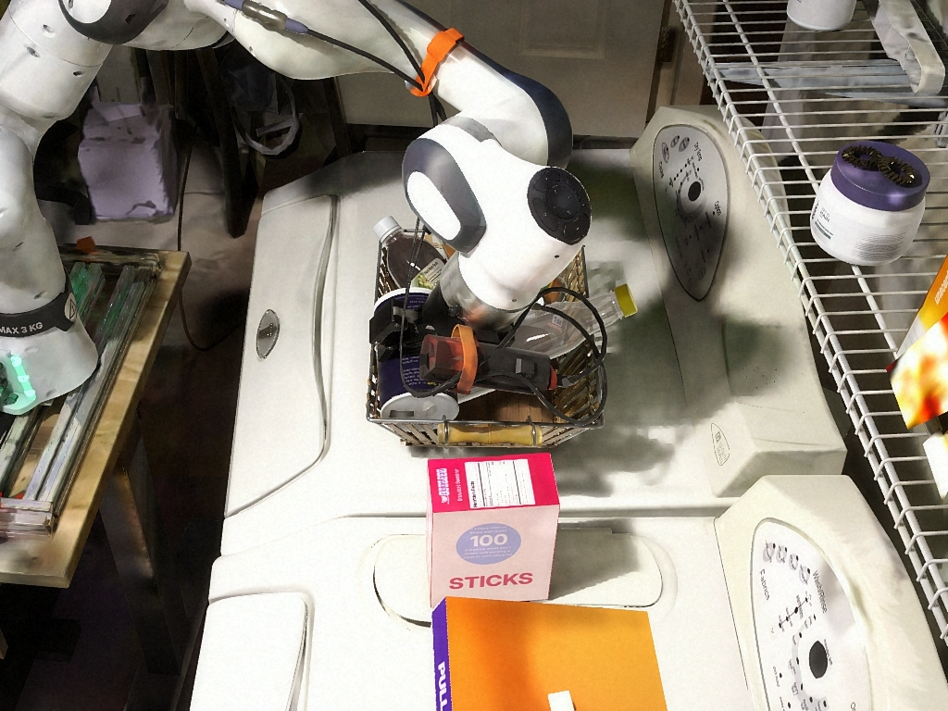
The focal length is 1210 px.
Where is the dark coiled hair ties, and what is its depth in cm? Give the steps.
Pixel: (873, 162)
Edge pixels: (844, 149), (915, 177)
Size in the image = sqrt((915 - 844)**2 + (177 - 149)**2) = 76 px
True size ~ 6.9 cm
Depth = focal length * true size / size in the image = 1210 * 6.9 / 76 = 109.9 cm
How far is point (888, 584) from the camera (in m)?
1.08
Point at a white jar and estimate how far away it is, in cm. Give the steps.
Pixel: (842, 239)
Edge pixels: (812, 207), (913, 238)
Size in the image = sqrt((913 - 812)**2 + (238 - 207)**2) = 106 px
True size ~ 9.7 cm
Depth = focal length * true size / size in the image = 1210 * 9.7 / 106 = 110.7 cm
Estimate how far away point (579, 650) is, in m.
0.87
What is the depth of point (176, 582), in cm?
203.4
